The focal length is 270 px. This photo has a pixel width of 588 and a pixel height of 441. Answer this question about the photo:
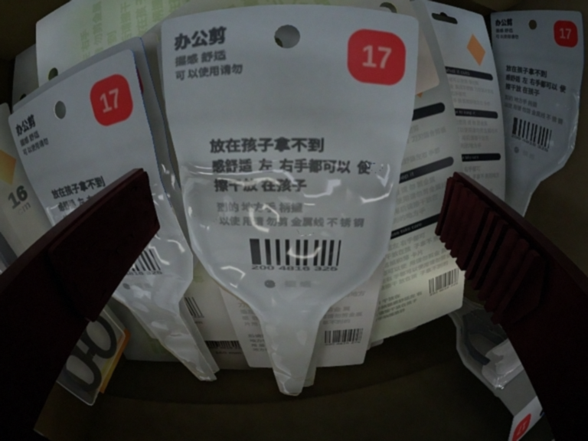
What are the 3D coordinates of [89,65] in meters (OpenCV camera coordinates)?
(-0.078, -0.059, 0.068)

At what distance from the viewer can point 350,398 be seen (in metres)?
0.159

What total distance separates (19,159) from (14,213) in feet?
0.111

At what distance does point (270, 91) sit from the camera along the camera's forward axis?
7.7 centimetres

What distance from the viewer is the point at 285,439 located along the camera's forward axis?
12.9 cm

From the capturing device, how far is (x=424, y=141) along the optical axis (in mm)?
120

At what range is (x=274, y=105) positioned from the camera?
0.079 metres

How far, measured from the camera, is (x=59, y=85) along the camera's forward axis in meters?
0.066

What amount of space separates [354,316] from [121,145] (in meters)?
0.148

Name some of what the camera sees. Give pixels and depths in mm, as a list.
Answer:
- scissors packet (538, 97): 113 mm

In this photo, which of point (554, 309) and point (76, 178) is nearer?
point (554, 309)

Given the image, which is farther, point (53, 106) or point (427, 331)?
point (427, 331)

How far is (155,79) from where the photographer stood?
8.5cm

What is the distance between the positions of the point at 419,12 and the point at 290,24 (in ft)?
0.250

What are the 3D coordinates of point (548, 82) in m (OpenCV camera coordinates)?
(0.168, -0.091, 0.101)

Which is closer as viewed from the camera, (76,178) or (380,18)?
(380,18)

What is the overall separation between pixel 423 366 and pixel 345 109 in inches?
8.32

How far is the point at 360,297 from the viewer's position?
14.1cm
